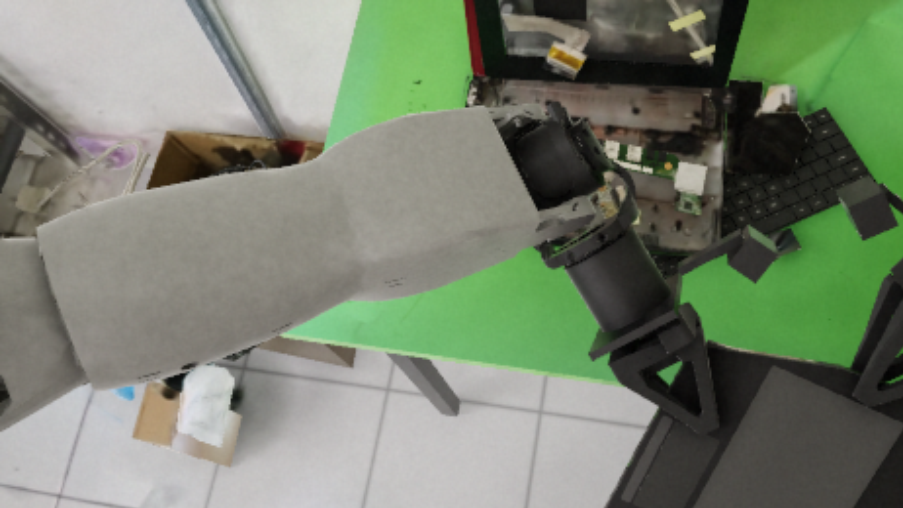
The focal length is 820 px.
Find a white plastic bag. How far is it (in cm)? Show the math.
Position in the image: (210, 409)
Edges: (197, 439), (211, 367)
Apparent size = √((211 − 197)² + (439 − 367)²) = 73 px
Physical size ≈ 11.6 cm
Distance = focal length × physical size ÷ apparent size = 820 × 11.6 ÷ 73 = 130.3 cm
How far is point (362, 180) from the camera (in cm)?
48.5
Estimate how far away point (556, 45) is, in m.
0.81
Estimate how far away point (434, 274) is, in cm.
53.1
